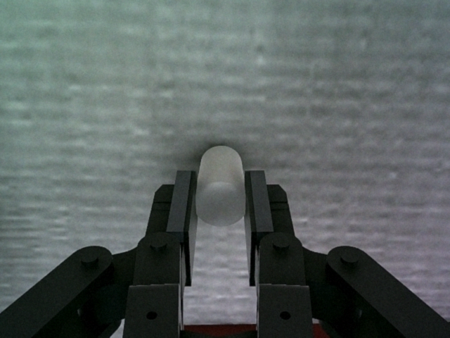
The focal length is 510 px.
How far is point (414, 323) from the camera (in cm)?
12.0
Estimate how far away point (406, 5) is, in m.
0.177
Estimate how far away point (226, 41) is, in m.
0.183
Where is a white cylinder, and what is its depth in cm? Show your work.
Location: (226, 202)
Endpoints: (196, 186), (244, 186)
Span in the image = 244 - 196 = 48 px
Real span ≈ 1.7 cm
Distance = focal length × real span / span in the image = 510 × 1.7 / 48 = 18.1 cm
